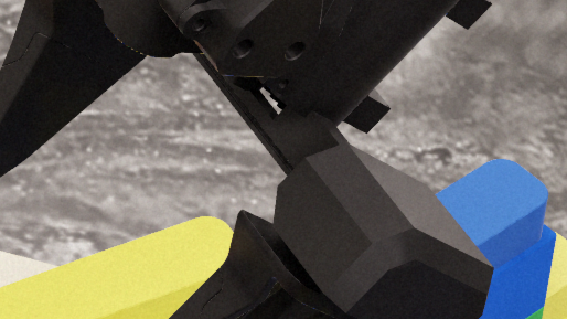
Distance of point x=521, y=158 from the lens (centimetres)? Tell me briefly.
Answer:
About 133.9 centimetres from the camera.
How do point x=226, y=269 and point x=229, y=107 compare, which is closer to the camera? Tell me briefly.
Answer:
Point x=226, y=269 is nearer the lens.
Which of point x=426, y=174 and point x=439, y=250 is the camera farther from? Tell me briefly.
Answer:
Point x=426, y=174, it's more distant.
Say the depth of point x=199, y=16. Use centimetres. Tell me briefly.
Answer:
About 81.2 centimetres from the camera.
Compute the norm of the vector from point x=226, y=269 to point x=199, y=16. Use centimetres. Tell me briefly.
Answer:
Looks like 8.4 centimetres.
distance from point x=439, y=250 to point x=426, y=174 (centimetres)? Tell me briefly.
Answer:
Just about 49.0 centimetres.
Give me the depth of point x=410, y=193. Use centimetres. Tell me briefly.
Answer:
The depth is 85.7 centimetres.
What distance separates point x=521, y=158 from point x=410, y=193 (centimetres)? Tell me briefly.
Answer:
It's about 48.6 centimetres.
